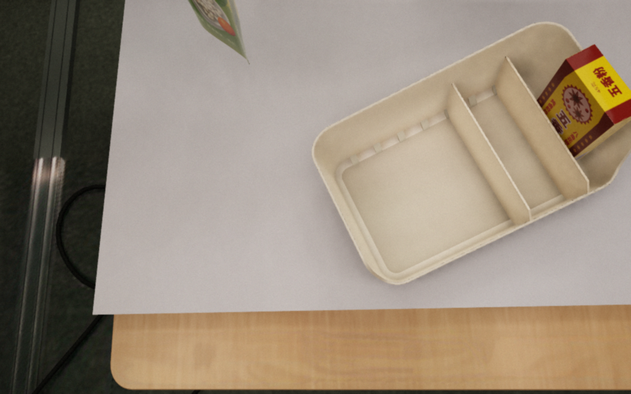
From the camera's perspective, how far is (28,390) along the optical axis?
3.583ft

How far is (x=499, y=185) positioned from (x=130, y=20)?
0.461 meters

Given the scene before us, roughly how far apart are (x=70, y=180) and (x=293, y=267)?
99.5cm

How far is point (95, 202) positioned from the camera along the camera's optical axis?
119.3 centimetres

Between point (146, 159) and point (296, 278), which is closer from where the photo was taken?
point (296, 278)

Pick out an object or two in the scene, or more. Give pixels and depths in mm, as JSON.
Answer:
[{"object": "cream divided bin", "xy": [492, 181], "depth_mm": 426}]

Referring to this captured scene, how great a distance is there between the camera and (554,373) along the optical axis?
1.356ft

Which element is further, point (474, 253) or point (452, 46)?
point (452, 46)

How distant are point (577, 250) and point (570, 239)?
0.011m

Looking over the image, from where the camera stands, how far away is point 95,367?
1095mm

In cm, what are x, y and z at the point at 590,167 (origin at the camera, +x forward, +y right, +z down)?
(41.6, 24.9, -2.7)

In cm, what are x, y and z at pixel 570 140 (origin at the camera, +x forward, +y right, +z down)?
(37.7, 20.9, -4.6)

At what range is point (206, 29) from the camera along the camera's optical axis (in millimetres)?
400

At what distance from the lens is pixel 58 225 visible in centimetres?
118.2

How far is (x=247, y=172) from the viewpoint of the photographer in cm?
48.5

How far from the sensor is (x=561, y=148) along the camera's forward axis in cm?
38.7

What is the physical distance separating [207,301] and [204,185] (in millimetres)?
121

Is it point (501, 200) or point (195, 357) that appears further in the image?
point (195, 357)
